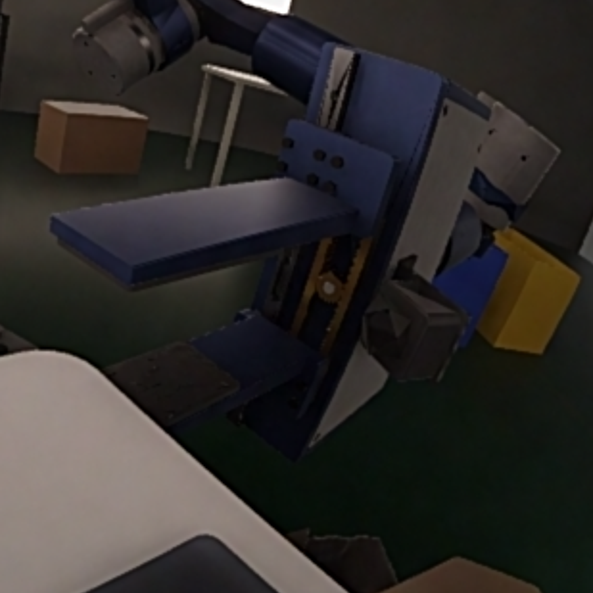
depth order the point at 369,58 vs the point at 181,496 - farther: the point at 369,58
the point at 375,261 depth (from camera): 17.2 centimeters
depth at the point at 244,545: 8.5 centimeters
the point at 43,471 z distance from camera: 8.3 centimeters
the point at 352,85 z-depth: 16.1 centimeters
